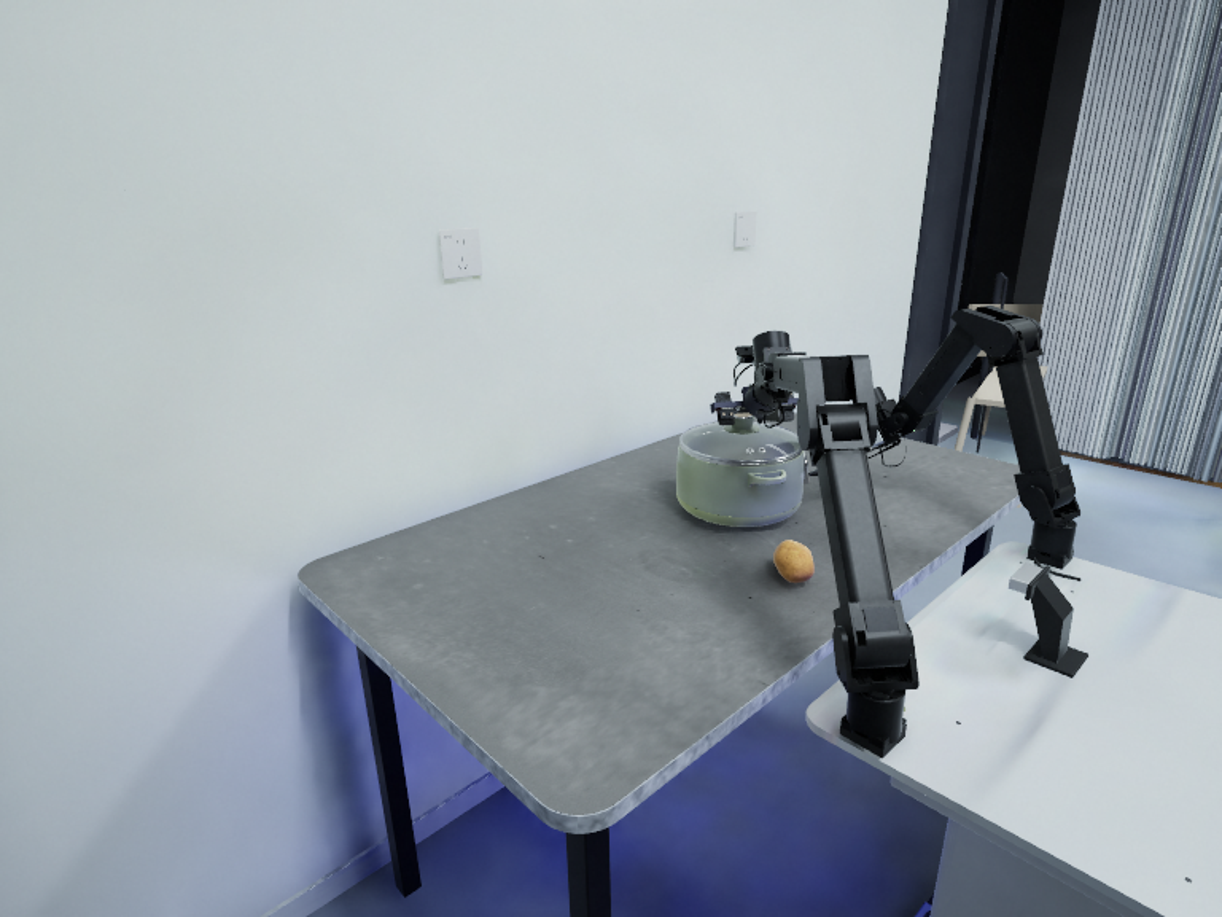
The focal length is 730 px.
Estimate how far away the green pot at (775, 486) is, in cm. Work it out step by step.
Actual span: about 23.9 cm
Edges: (676, 482), (803, 491)
Span in the image = sqrt((803 - 676)^2 + (491 - 482)^2) = 127 px
Distance from the camera = focal length * actual span / span in the image = 730 * 23.9 / 127 = 137.4 cm
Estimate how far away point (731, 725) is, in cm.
89.5
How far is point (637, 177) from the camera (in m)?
1.59
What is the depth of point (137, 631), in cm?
112.2
